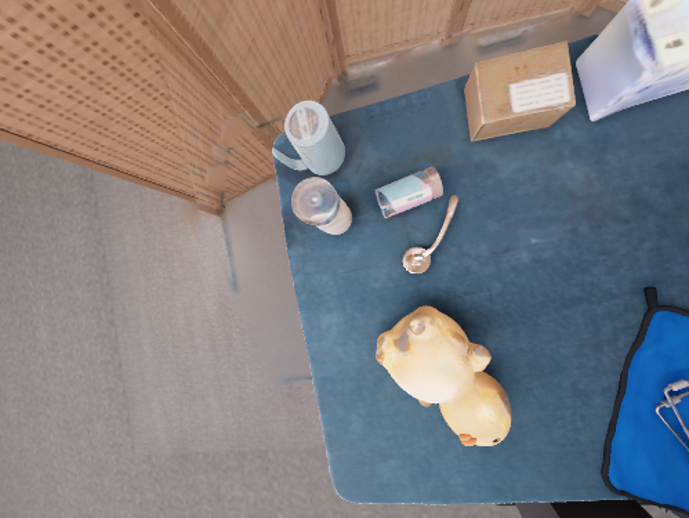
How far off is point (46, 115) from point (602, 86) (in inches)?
42.08

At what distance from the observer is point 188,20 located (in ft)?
1.722

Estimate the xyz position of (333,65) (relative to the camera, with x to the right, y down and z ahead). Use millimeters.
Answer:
(-53, -875, 1158)

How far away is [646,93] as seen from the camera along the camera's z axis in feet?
1.129

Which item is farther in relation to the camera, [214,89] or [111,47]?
[214,89]

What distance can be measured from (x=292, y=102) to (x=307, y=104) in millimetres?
752

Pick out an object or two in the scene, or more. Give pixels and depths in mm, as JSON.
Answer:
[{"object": "brown cardboard box", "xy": [501, 109], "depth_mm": 360}, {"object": "wire stand", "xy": [684, 383], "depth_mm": 347}, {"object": "blue cloth", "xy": [645, 453], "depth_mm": 370}, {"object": "metal spoon", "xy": [414, 260], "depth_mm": 434}, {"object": "yellow plush toy", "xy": [466, 404], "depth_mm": 334}]

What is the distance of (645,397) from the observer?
1.225 feet

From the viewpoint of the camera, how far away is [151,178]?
2.977 ft

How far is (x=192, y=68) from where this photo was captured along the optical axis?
1.982ft

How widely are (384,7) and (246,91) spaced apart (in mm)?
651

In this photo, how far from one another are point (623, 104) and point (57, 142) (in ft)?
3.829

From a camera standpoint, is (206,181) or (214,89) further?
(206,181)

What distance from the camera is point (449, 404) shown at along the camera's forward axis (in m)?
0.347

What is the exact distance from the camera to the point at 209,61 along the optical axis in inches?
23.76

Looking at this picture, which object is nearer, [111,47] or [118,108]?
[111,47]

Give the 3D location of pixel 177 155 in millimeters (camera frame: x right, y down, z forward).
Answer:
(-566, -347, 851)

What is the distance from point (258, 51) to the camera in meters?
0.733
